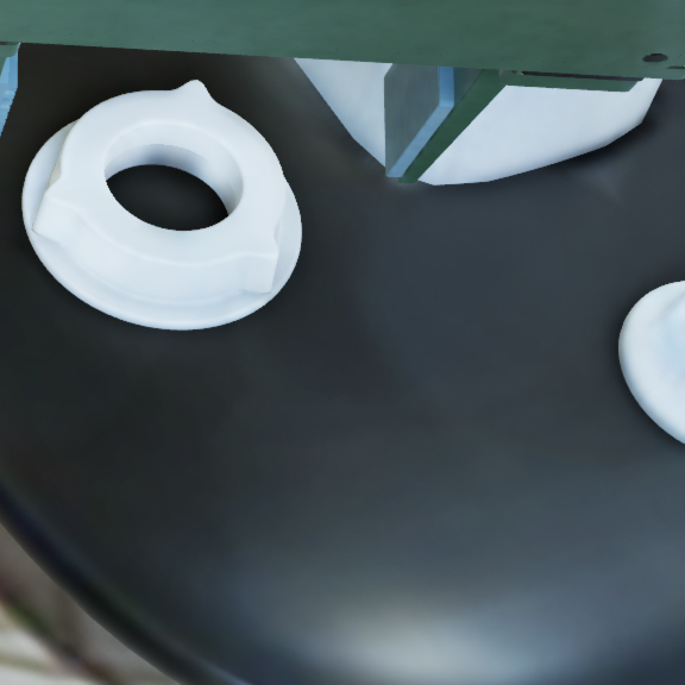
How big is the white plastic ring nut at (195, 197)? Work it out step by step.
Physical size ~ 6.1 cm
Edge pixels: (48, 271), (276, 157)
Size in pixels = sqrt((276 - 48)**2 + (271 - 157)**2) = 255 px
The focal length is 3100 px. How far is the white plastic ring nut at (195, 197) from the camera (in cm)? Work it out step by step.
Distance from the camera = focal length * physical size / size in pixels = 3100 * 6.1 / 255 = 74.2 cm
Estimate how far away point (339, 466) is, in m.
0.69
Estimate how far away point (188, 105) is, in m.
0.72
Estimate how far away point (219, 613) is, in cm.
66.7
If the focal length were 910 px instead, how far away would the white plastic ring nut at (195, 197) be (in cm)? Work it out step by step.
Distance from the camera = focal length * physical size / size in pixels = 910 * 6.1 / 255 = 21.8 cm
